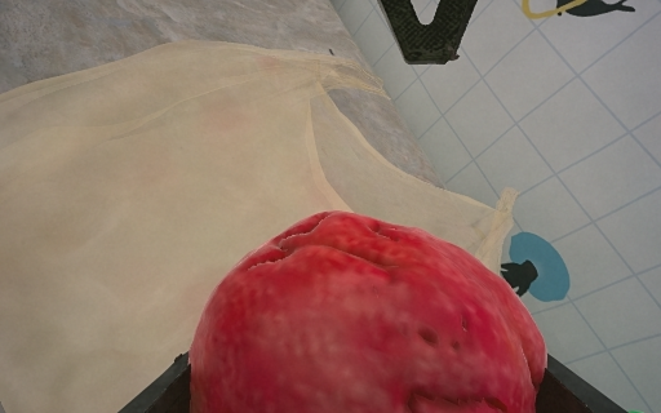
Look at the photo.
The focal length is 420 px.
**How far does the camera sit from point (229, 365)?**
Roughly 2.7 in.

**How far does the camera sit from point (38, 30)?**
Roughly 13.4 in.

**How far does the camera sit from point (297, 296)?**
Roughly 2.6 in.

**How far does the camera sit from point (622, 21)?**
Roughly 16.7 in.

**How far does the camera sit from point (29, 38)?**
Roughly 13.1 in.

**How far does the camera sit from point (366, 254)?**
Roughly 2.8 in.

